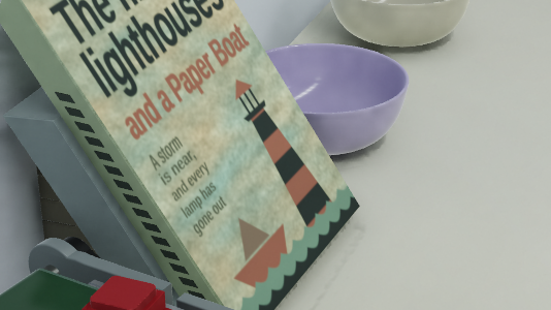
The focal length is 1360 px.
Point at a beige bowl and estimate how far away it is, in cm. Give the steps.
Pixel: (389, 11)
Edge pixels: (330, 1), (469, 1)
Size in the image = 469 - 330 = 139 px
Real size ≈ 12.1 cm
Distance from the camera = focal length × real size / size in the image = 1360 × 12.1 / 139 = 118.4 cm
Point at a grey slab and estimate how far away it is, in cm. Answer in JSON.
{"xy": [120, 244], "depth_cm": 79.9}
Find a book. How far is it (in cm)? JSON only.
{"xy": [217, 230], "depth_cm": 81.3}
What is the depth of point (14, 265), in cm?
85.1
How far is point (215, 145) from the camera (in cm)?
83.5
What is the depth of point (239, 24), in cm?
89.0
